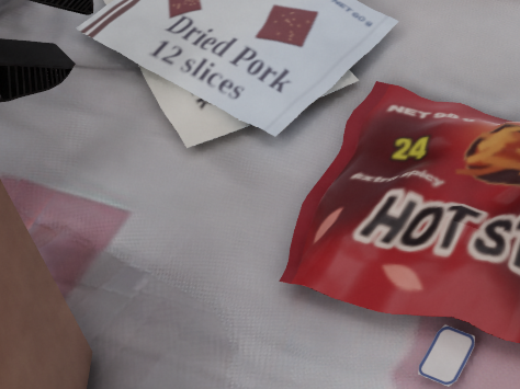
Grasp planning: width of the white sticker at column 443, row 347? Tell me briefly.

2.0 cm wide.

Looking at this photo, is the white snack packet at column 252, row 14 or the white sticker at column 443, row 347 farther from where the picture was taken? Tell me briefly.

The white snack packet is further.

